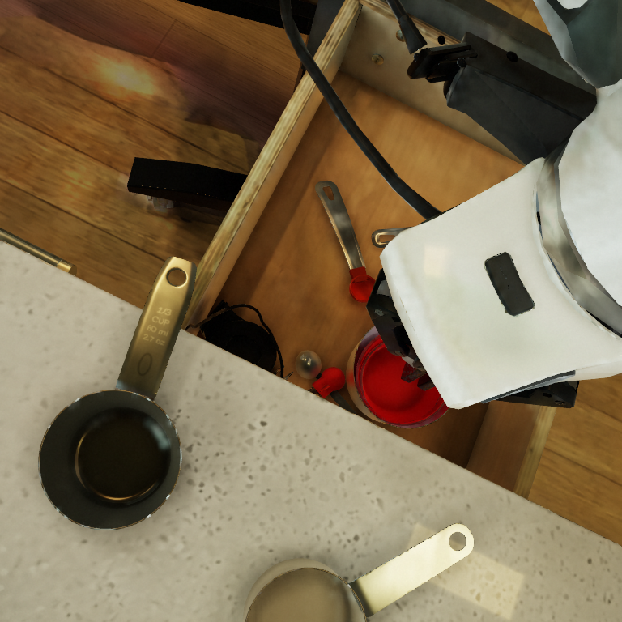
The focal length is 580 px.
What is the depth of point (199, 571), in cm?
28.4
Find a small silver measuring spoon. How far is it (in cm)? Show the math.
Position in the image: (309, 360)
Edges: (308, 349), (308, 378)
Span in the image = 378 - 349 = 29 px
Actual span: about 2.3 cm
Depth = focal length * actual span / span in the image = 580 * 2.3 / 29 = 46.0 cm
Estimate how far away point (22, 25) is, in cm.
131.7
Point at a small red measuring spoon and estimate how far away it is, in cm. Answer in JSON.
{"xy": [334, 382], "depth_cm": 45.8}
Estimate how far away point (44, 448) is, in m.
0.258
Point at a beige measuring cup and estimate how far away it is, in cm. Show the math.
Position in the image: (305, 585)
Edges: (243, 608), (456, 562)
Span in the image = sqrt((456 - 243)^2 + (608 - 562)^2) = 218 px
Actual span: about 10.2 cm
Depth = focal length * actual span / span in the image = 580 * 10.2 / 218 = 27.1 cm
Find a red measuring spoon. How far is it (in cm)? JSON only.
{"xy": [359, 292], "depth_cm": 49.0}
